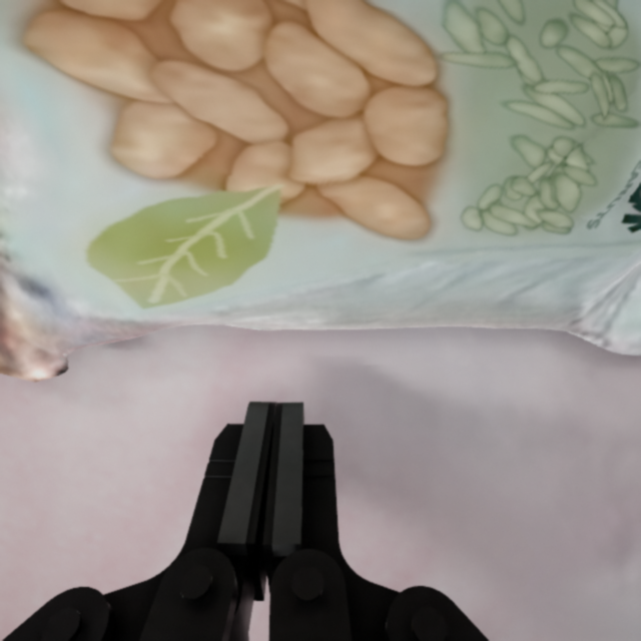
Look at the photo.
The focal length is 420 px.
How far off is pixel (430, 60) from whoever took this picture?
72 mm

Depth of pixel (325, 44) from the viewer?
72 mm

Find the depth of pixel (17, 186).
91 mm

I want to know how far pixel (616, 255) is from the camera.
93 mm

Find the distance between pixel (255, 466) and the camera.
86 mm

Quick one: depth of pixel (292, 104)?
76 mm

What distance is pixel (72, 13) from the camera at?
74 mm

